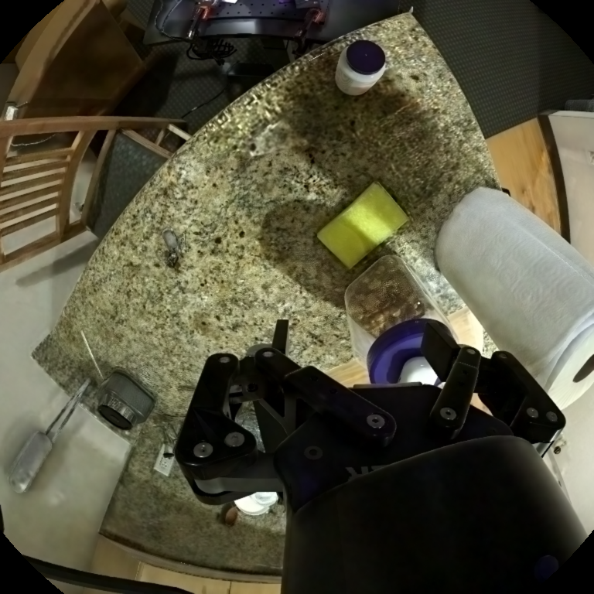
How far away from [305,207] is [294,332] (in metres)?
0.229

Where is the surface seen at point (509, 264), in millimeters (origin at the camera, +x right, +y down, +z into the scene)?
(215, -33, 201)

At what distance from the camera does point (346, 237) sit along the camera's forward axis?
356mm

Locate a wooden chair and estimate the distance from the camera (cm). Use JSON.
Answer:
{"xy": [124, 179], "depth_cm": 63.0}

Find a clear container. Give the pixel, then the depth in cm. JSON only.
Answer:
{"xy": [371, 297], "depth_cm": 33.4}

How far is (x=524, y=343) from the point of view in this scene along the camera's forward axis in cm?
16.2

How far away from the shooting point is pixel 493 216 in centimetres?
24.9

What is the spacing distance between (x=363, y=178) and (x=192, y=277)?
320 millimetres

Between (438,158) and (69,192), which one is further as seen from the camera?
(69,192)

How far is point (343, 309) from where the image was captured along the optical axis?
0.443m

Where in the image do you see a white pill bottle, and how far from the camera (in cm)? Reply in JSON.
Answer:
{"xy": [346, 74], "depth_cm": 19.5}

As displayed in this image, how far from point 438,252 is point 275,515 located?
140.9 cm

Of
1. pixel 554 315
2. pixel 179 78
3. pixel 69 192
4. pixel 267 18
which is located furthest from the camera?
pixel 179 78

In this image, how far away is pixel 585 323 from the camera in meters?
0.109

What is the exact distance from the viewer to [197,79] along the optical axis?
36.08 inches

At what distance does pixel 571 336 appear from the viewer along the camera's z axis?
0.383ft

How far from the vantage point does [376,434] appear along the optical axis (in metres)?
0.063

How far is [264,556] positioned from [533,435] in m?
1.402

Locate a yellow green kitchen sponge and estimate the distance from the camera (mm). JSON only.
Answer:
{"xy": [348, 230], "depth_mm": 351}

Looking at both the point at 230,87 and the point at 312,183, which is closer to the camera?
the point at 312,183

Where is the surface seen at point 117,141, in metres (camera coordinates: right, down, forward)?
(-0.569, -0.490, 0.580)
